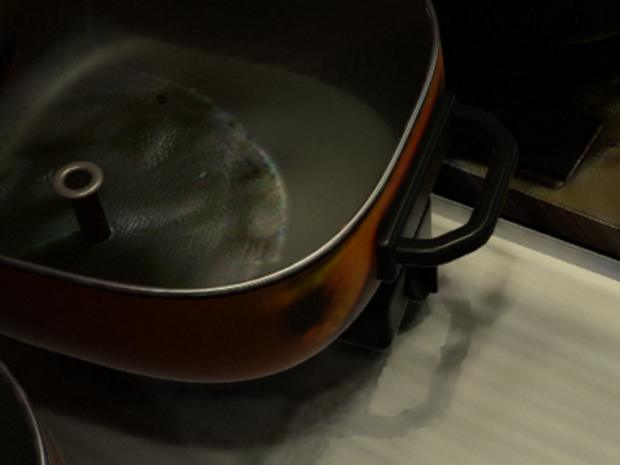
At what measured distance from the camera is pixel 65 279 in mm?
549

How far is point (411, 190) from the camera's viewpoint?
2.004ft

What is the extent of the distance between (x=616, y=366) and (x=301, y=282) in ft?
0.740

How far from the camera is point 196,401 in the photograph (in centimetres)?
67.8

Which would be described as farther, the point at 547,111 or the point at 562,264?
the point at 547,111

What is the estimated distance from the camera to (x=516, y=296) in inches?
27.99

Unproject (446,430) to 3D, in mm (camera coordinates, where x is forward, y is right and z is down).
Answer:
(652, 77, 112)

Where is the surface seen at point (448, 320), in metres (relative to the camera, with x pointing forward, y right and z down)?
(0.702, 0.084, 0.054)

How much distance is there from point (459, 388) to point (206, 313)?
0.627 ft

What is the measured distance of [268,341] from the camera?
56.6cm

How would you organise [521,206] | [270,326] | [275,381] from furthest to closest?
[521,206], [275,381], [270,326]

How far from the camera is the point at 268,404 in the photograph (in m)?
0.672

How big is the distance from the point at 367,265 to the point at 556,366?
0.157 meters

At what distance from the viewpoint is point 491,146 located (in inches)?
25.26

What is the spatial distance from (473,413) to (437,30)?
8.60 inches

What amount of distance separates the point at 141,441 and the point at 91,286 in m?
0.145

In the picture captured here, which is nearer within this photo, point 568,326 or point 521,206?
point 568,326

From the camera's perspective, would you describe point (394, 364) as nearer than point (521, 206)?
Yes

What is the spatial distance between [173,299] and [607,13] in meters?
0.342

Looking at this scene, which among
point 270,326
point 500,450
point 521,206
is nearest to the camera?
point 270,326

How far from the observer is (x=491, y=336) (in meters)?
0.692

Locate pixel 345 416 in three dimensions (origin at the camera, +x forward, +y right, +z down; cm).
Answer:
(66.3, 2.0, 10.5)

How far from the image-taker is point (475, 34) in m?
0.795
